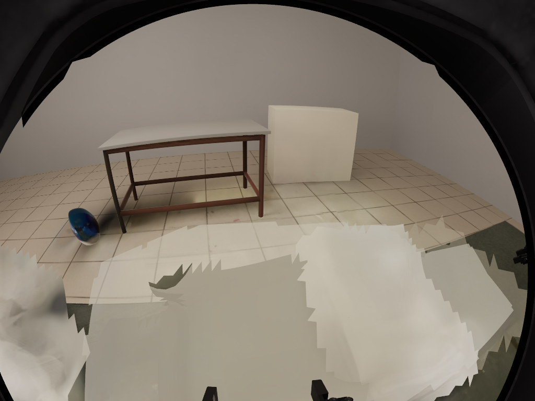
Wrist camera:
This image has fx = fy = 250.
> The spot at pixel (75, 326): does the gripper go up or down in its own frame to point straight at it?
down
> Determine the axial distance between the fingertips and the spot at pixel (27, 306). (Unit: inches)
6.0 in
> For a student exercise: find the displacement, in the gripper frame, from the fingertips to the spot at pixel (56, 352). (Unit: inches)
left: 12.3 in, down: 3.0 in, forward: 4.3 in
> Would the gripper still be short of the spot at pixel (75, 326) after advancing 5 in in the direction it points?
yes
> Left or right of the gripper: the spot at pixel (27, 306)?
left
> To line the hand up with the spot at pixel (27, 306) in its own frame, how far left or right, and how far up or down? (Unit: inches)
left: 16.6 in, down: 1.3 in
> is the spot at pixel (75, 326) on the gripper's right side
no
